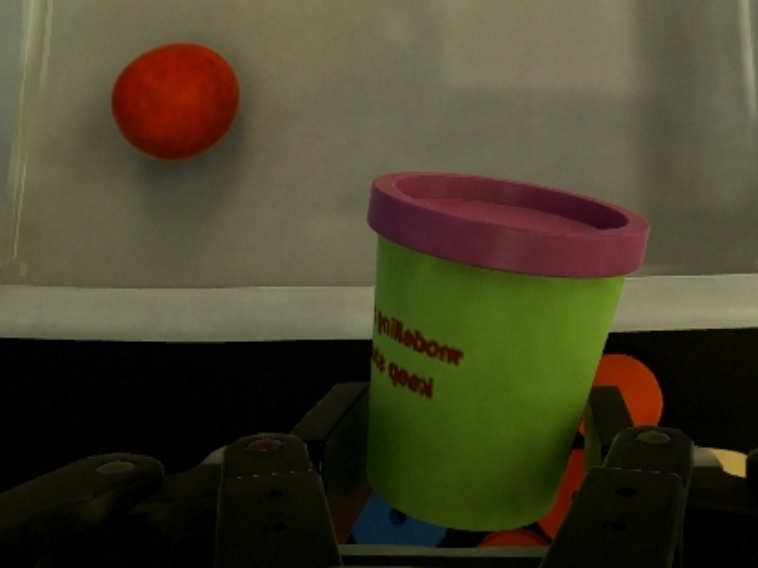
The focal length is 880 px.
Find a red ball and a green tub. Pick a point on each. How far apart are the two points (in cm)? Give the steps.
Red ball: pixel (198, 84), depth ≈ 32.1 cm
Green tub: pixel (461, 411), depth ≈ 14.5 cm
Offset in the image plane ≈ 13.4 cm
Depth offset = 32.1 − 14.5 = 17.6 cm
Straight-line distance = √(offset in the image plane² + depth offset²) = √(13.4² + 17.6²) = 22.1 cm
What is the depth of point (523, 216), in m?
0.169
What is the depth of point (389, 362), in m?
0.151
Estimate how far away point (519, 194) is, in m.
0.177
